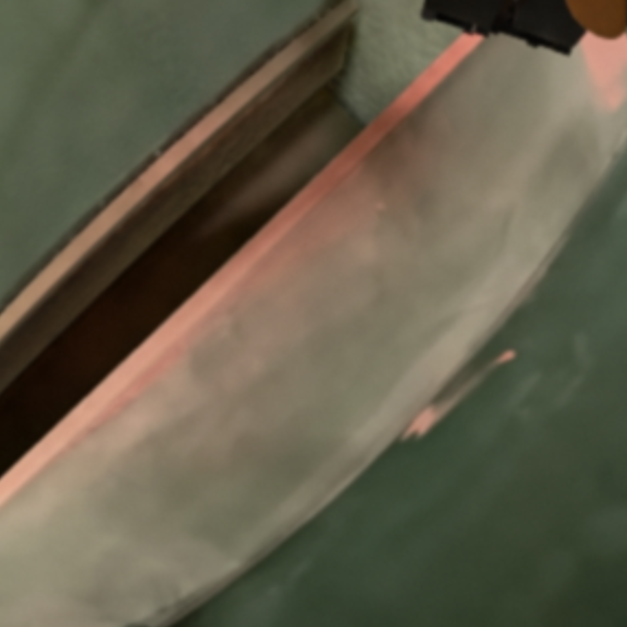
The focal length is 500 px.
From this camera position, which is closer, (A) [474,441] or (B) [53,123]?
(A) [474,441]

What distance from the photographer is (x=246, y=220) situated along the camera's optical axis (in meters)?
0.786

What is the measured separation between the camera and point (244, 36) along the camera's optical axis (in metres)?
0.446

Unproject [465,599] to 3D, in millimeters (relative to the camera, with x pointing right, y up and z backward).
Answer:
(55, -104, -156)

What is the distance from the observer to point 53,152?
0.379 meters

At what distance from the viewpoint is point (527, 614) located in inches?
5.28

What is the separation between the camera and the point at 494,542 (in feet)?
0.551

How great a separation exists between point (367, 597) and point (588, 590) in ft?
0.304

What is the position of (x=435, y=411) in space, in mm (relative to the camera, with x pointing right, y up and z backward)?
(64, -52, -258)

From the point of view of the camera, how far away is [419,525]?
0.203m

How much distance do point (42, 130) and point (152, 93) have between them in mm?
113

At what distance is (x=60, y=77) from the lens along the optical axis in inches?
12.80

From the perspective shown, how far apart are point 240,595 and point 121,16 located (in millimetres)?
407

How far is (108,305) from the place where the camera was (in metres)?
0.754

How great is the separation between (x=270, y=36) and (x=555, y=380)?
0.447 metres

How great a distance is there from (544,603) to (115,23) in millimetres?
436

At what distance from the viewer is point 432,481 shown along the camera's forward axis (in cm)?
21.9

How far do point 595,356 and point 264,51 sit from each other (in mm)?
454

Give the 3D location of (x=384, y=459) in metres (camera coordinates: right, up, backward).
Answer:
(0.038, -0.077, -0.258)
